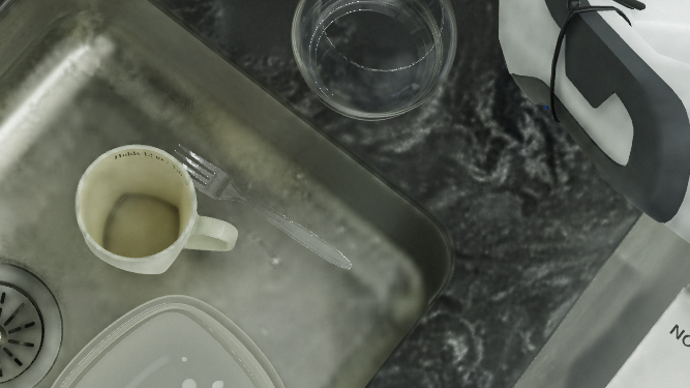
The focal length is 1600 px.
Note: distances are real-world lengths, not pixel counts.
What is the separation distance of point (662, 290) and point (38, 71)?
3.431ft

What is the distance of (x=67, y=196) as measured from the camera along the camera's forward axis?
1337mm

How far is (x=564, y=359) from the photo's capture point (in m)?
2.074

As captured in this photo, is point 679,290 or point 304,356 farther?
point 679,290

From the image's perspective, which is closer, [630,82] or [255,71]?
[630,82]

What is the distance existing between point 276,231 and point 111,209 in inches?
5.46

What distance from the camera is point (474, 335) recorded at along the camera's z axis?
3.895 feet

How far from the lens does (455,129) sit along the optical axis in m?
1.227

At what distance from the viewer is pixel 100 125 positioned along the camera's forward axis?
1.353m

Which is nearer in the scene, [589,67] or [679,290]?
[589,67]

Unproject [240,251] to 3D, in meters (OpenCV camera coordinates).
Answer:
(-0.087, 0.048, 1.338)

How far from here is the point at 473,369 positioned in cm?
118.0

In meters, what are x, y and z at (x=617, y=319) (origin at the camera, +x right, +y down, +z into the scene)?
(0.355, 0.163, 2.094)

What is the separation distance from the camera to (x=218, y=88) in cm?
131.2

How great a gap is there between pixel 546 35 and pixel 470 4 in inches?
16.08

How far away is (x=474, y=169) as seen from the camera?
1221 millimetres

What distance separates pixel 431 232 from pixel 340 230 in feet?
0.402
